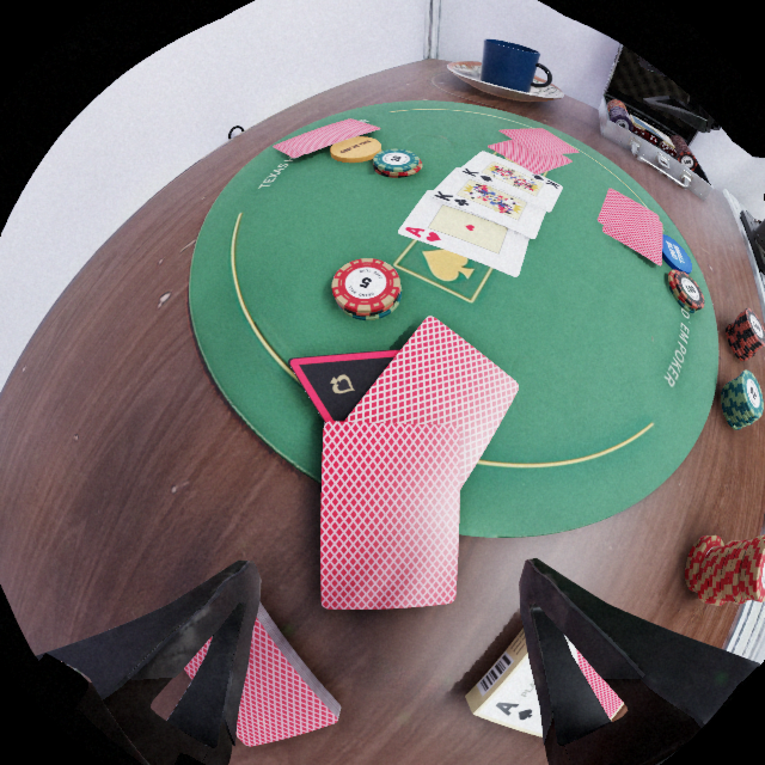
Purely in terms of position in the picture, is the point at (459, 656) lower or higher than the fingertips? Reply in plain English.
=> In the picture, the point at (459, 656) appears lower than the fingertips.
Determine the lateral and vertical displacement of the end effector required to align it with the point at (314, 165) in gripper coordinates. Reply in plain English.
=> To center the point at (314, 165) on the tool axis, the gripper moves 68 mm left and 202 mm up.
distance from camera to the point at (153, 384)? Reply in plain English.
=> Estimated at 175 mm.
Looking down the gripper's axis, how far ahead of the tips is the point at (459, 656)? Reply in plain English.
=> I'd say 8 mm.
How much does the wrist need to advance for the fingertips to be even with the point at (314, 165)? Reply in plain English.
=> About 233 mm along the axis.
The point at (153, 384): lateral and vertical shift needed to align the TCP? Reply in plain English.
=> Needs 152 mm left and 32 mm up to point at the point at (153, 384).
